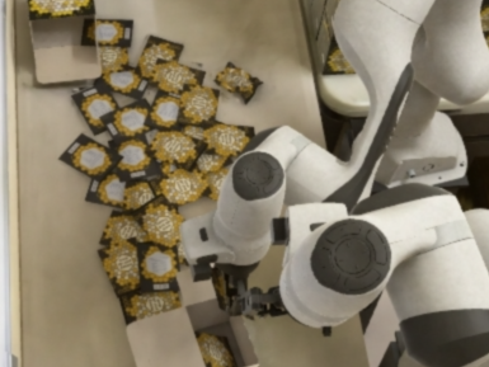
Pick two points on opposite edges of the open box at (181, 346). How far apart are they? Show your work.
Real size: about 19.8 cm
Opposite edges: (134, 361), (246, 327)
Apparent size = sqrt((246 - 134)^2 + (361 - 327)^2) = 117 px
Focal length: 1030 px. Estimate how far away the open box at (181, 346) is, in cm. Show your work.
Depth = focal length * real size / apparent size = 1030 * 19.8 / 117 = 174.3 cm
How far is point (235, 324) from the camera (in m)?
1.788
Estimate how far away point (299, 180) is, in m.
1.410
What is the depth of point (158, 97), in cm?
206.8
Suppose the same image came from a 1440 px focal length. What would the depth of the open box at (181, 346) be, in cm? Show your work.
Depth = focal length * real size / apparent size = 1440 * 19.8 / 117 = 243.7 cm
